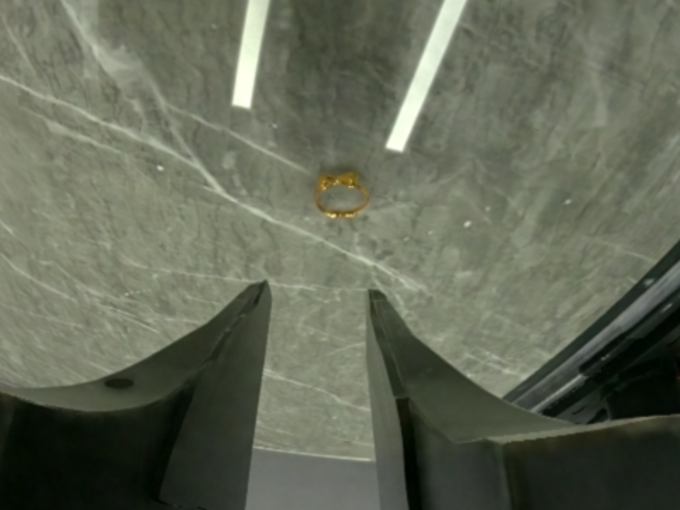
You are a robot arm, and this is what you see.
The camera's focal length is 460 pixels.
| depth reading for the spot at <66, 337> (millimetres) | 288 |
| range the gold ring at <324, 183> to the spot at <528, 86> (millimetres) | 79 |
| 3D distance between the spot at <66, 337> and the spot at <337, 296> (millimetres) | 207 |
| the gold ring at <324, 183> compared to the spot at <68, 237>, nearer | gold ring at <324, 183> |
| Euclidean the spot at <7, 338>–the spot at <79, 14> (millimetres) | 304 |
| farther target (the spot at <79, 14>, the spot at <589, 348>) | spot at <589, 348> |
